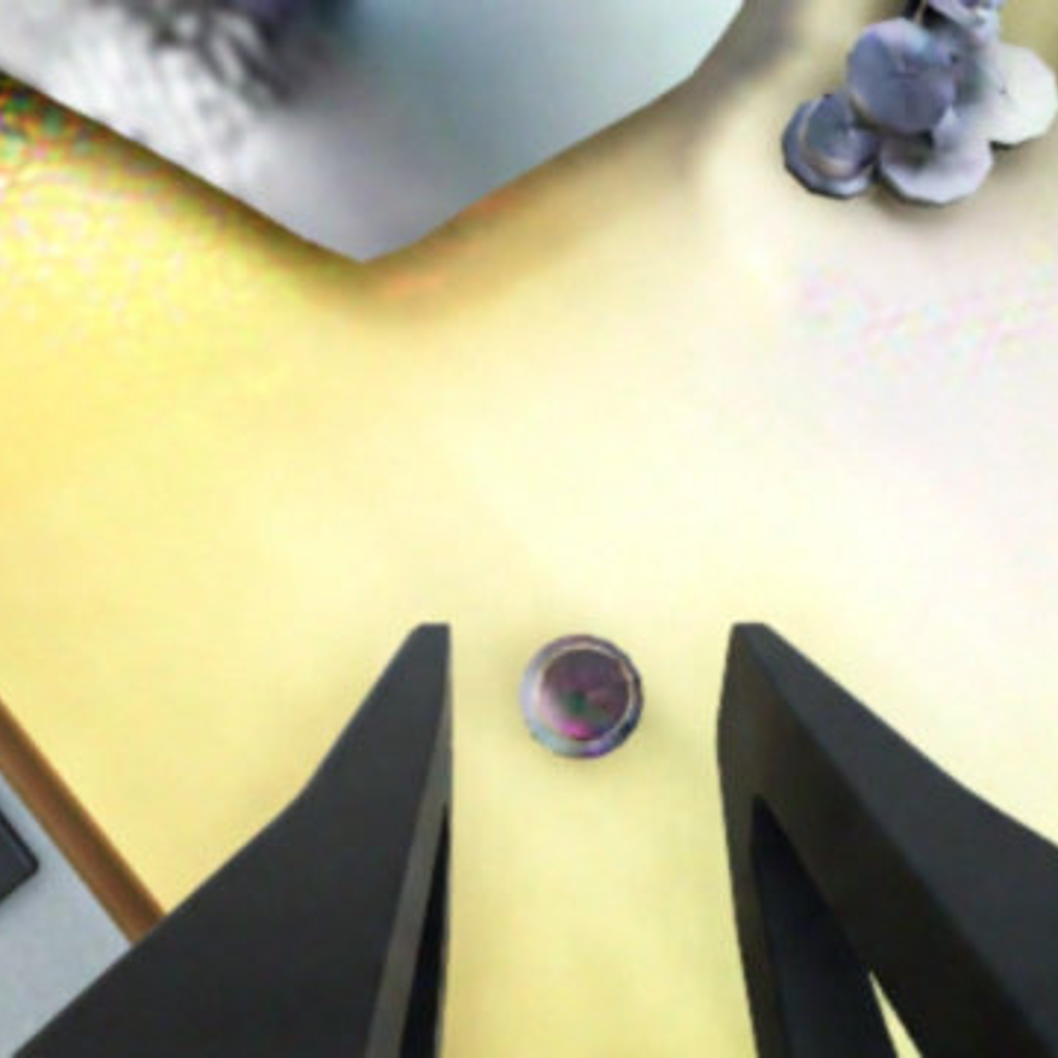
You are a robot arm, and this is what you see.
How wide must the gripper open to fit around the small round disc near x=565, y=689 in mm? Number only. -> 13
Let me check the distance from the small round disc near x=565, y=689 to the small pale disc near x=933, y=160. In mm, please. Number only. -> 73
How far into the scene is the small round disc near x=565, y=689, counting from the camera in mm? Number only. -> 129
